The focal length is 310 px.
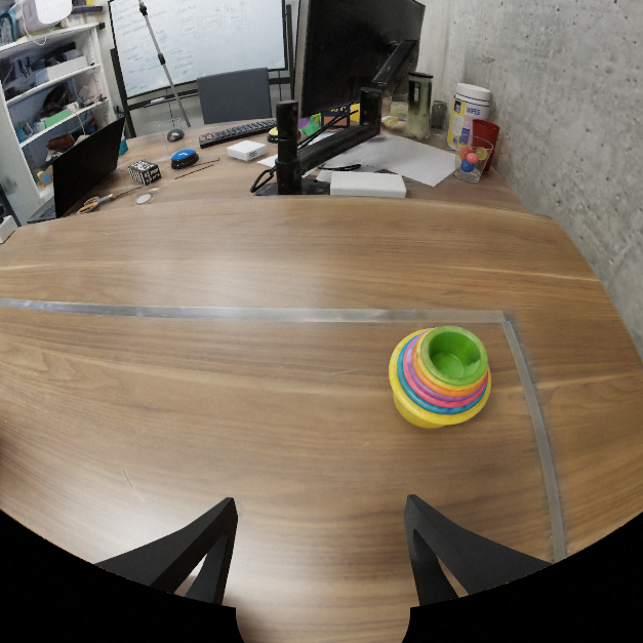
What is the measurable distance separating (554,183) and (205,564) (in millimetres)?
727

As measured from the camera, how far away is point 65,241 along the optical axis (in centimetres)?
45.4

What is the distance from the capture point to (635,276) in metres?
0.273

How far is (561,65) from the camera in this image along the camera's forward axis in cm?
31.0

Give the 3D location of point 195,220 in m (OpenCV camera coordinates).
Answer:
(-0.207, -0.161, 0.453)

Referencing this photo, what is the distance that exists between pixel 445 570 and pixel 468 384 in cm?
15.2

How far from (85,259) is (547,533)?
70.3cm

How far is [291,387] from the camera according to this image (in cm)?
27.7

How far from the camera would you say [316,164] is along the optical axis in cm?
52.6

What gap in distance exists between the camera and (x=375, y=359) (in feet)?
0.959

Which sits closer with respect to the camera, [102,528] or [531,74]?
[102,528]

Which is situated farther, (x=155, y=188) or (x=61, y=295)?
(x=155, y=188)

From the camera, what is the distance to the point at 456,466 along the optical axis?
22.3 cm

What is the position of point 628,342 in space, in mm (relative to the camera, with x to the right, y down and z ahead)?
(427, 41, 277)

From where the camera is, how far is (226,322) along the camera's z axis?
324mm

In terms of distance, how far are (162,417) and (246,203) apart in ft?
1.199

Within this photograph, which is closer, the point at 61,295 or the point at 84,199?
the point at 61,295
